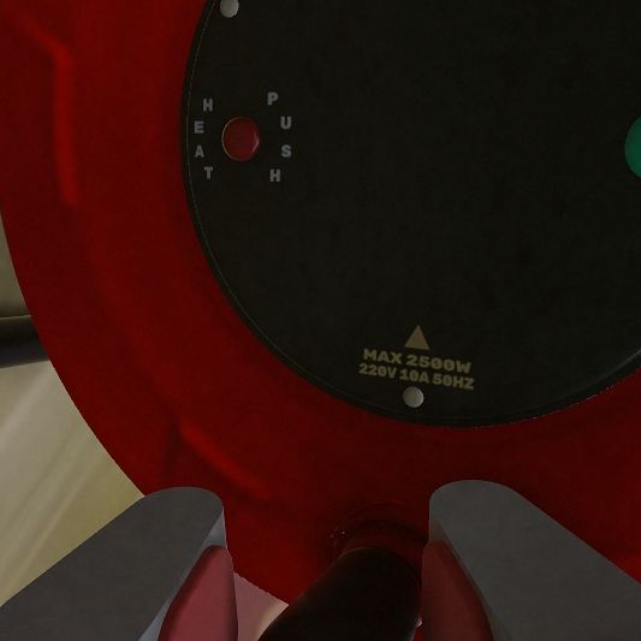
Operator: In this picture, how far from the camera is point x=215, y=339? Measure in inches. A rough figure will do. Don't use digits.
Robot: Seven inches.
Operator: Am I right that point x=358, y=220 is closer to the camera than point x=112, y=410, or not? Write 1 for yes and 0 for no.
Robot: 1
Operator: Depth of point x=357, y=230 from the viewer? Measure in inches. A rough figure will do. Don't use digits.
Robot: Six inches.
